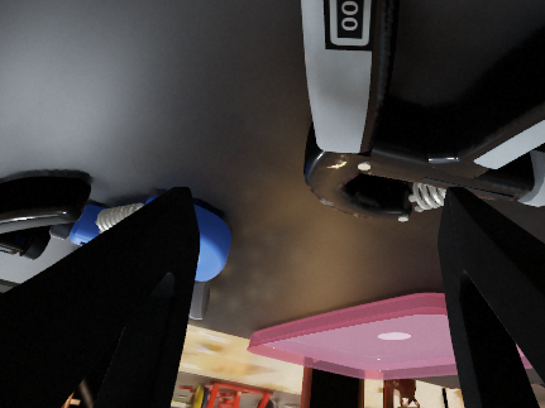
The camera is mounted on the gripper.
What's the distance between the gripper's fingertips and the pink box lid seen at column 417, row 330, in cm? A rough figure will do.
38 centimeters.

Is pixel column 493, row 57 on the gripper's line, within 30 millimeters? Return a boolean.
False

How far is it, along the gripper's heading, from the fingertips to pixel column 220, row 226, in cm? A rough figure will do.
12 centimeters.

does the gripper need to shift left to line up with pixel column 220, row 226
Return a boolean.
True

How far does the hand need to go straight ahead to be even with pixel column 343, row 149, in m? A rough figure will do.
0.06 meters.

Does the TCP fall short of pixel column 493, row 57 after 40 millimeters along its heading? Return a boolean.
True

